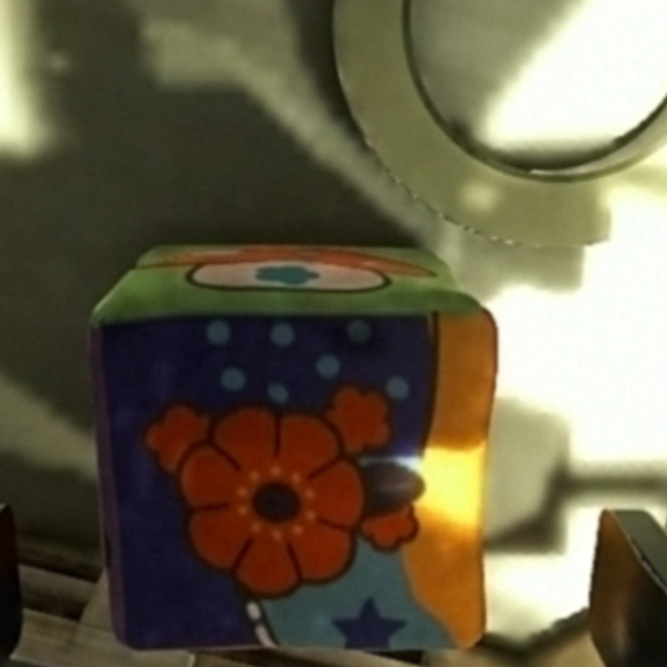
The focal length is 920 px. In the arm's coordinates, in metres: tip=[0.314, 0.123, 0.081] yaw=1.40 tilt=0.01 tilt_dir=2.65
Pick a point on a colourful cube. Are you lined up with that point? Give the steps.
Colourful cube: pixel (226, 522)
Where the gripper would land: (310, 456)
Gap right in the picture: about -0.018 m
Gap up in the picture: about -0.014 m
Picture right, in the arm's axes = (cos(yaw), sin(yaw)) = (cos(1.40), sin(1.40)) = (0.170, 0.985)
Picture up, in the arm's axes = (-sin(yaw), cos(yaw)) = (-0.985, 0.170)
Move = gap right * picture right + gap up * picture up = -0.018 * (0.170, 0.985) + (-0.014) * (-0.985, 0.170) = (0.011, -0.020) m
New position = tip + move = (0.314, 0.123) + (0.011, -0.020) = (0.325, 0.103) m
Distance to move = sqrt(0.011^2 + (-0.020)^2) = 0.023 m
Lined up (within 0.02 m)? 0.023 >= 0.02, so no
